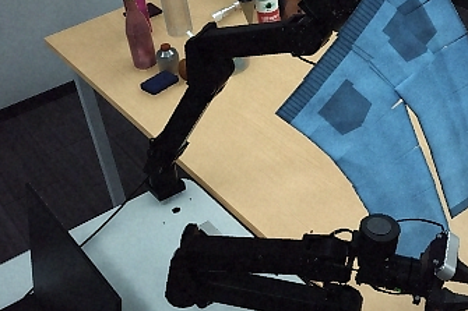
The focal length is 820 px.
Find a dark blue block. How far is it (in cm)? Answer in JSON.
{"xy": [164, 82], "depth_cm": 217.0}
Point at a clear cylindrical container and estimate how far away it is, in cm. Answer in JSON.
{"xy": [176, 24], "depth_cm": 237.1}
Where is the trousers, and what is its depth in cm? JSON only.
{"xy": [389, 169], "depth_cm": 137.1}
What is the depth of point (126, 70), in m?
2.285
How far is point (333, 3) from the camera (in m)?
1.309
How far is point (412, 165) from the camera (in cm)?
137.7
